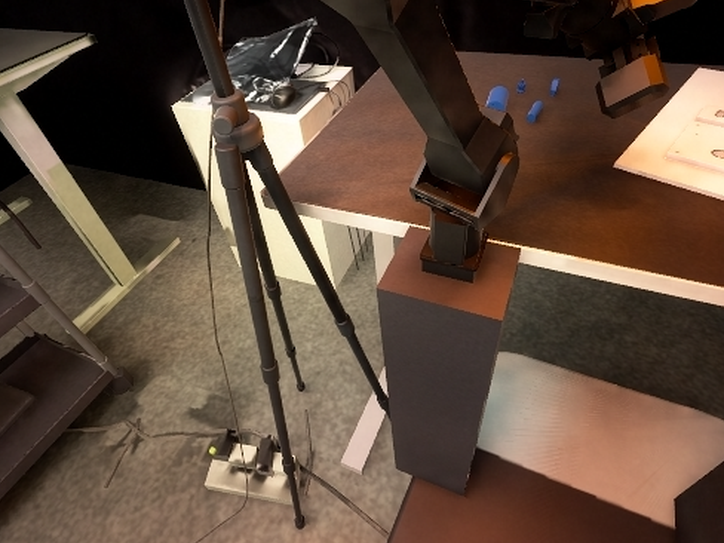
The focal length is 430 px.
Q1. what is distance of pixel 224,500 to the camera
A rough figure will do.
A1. roughly 46 in

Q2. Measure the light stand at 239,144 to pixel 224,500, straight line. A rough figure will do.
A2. roughly 41 in

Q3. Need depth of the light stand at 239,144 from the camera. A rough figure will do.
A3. roughly 19 in

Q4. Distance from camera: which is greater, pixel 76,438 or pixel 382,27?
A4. pixel 76,438

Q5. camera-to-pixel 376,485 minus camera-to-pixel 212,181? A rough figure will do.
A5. roughly -13 in

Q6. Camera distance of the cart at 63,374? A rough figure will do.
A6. roughly 54 in

